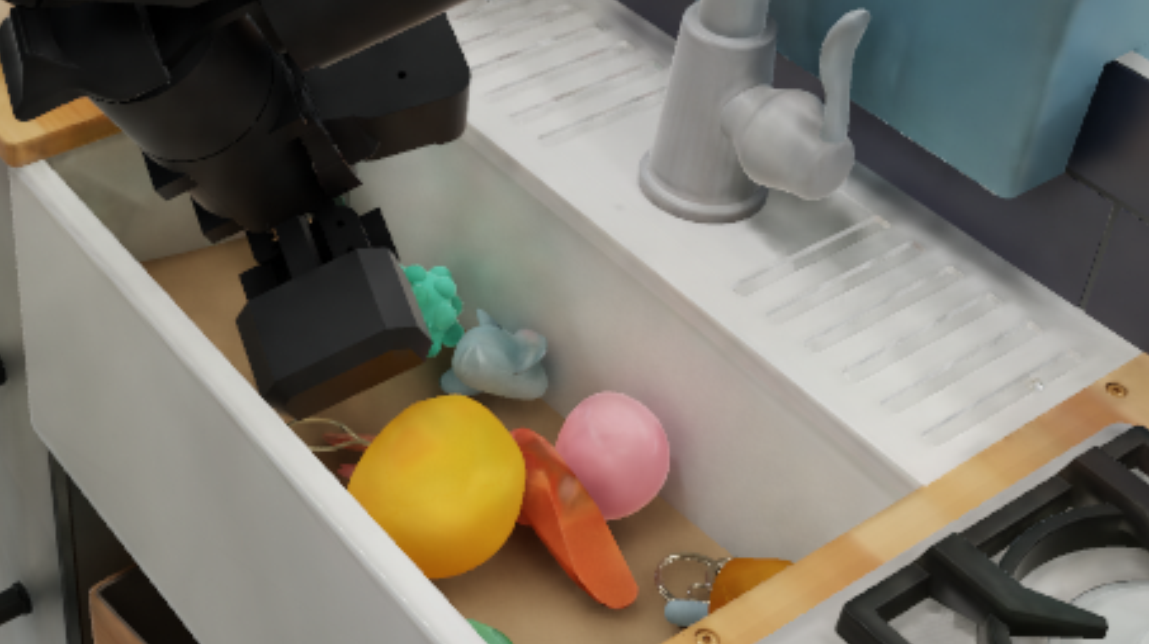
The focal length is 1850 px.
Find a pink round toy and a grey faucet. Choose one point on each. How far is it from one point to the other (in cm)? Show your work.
Pink round toy: pixel (615, 475), depth: about 68.0 cm
Grey faucet: pixel (726, 145), depth: about 68.3 cm
Difference in the image plane: about 12.8 cm
Depth difference = 68.3 - 68.0 = 0.3 cm
Straight-line distance = sqrt(difference in the image plane^2 + depth difference^2) = sqrt(12.8^2 + 0.3^2) = 12.8 cm
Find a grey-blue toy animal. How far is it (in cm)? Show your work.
Location: (488, 351)
Edge pixels: (456, 349), (547, 385)
Apparent size = sqrt((547 - 456)^2 + (385 - 349)^2) = 98 px
Real size: about 4.0 cm
Depth = focal length * real size / apparent size = 1850 * 4.0 / 98 = 75.5 cm
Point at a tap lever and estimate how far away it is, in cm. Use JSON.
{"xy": [830, 62], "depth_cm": 63.0}
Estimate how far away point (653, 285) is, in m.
0.678
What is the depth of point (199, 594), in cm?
71.0
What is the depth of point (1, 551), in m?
0.965
